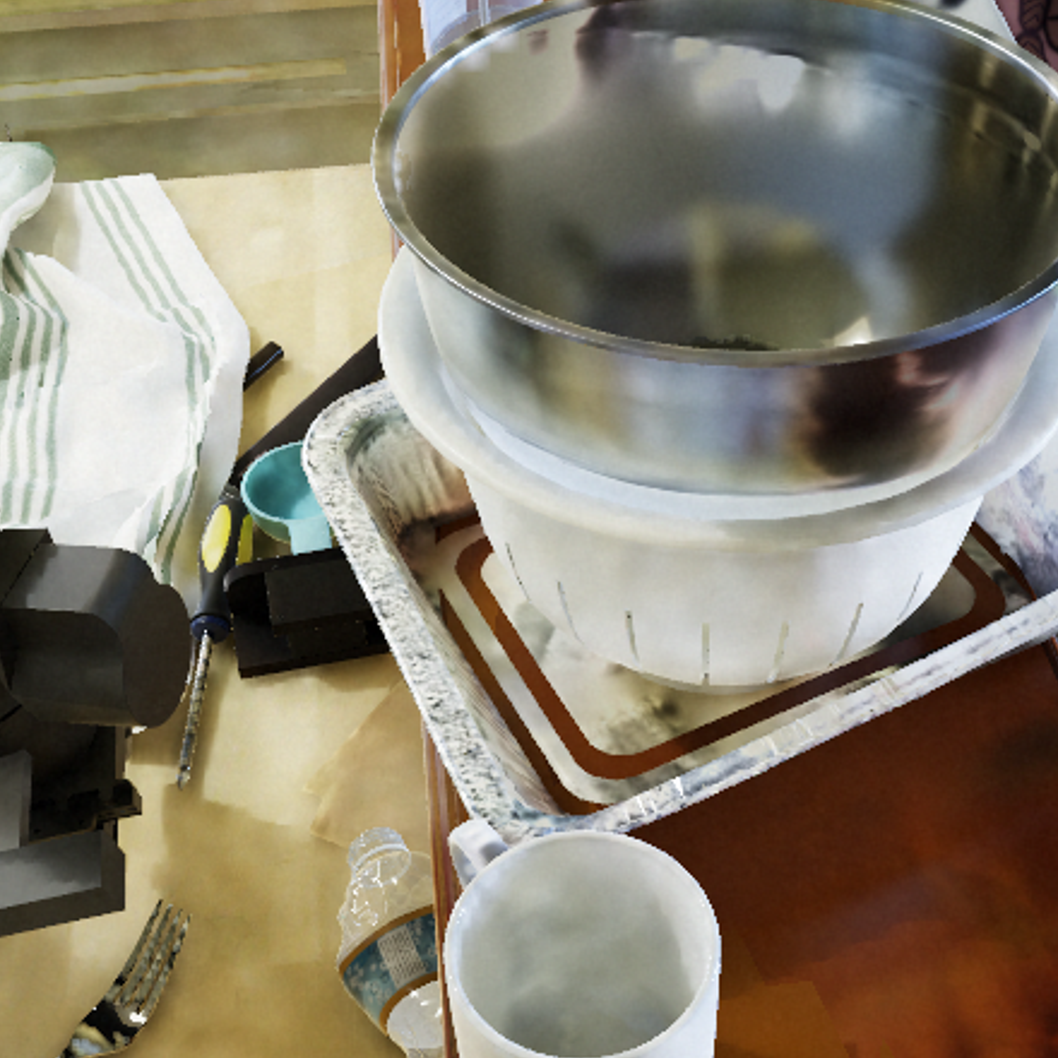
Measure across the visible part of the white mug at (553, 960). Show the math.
Actual span ≈ 8.1 cm
Opposite edges: (445, 960), (718, 960)
Apparent span = 718 - 445 = 273 px
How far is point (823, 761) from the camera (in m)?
0.682
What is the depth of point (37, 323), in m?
1.123
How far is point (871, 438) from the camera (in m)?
0.542
